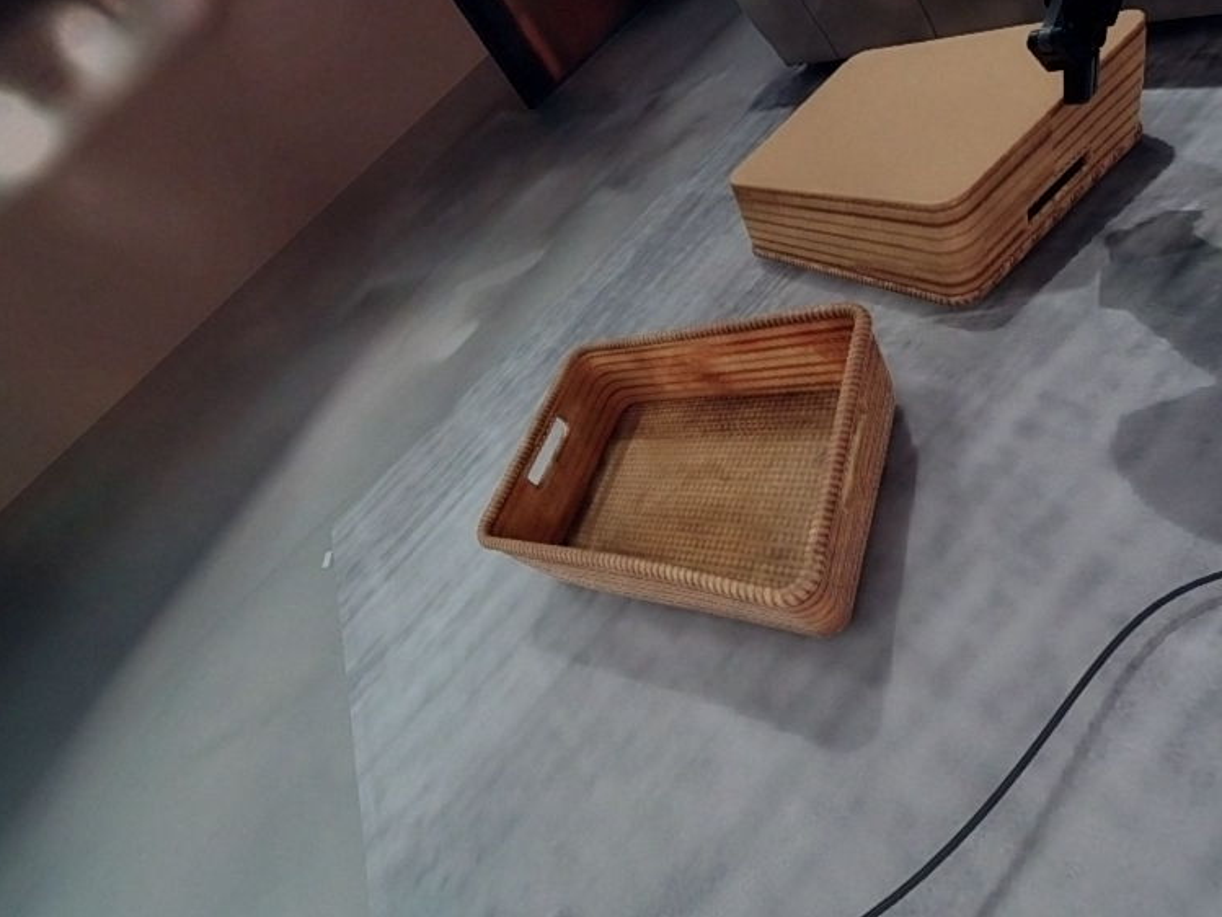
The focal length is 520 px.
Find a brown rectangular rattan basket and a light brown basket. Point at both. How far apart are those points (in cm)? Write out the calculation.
Brown rectangular rattan basket: pixel (708, 415), depth: about 67.7 cm
Light brown basket: pixel (979, 149), depth: about 51.6 cm
Offset in the image plane: about 35.6 cm
Depth offset = 67.7 - 51.6 = 16.1 cm
Distance = sqrt(offset in the image plane^2 + depth offset^2) = sqrt(35.6^2 + 16.1^2) = 39.1 cm
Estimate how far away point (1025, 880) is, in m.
0.317
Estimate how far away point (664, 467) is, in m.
0.665
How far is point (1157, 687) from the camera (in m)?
0.333
